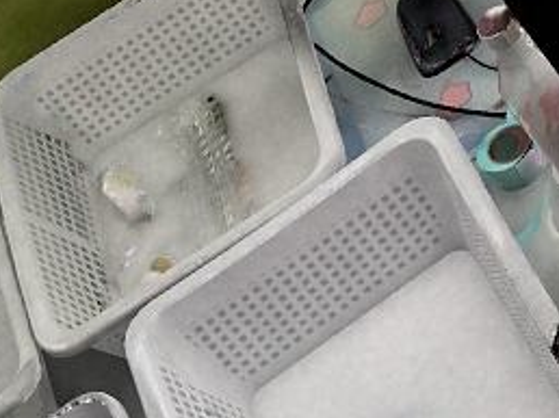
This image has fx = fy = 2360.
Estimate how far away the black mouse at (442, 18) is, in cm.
208.6
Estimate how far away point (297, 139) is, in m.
2.104
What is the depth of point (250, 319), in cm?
189.5
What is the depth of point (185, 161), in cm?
217.1
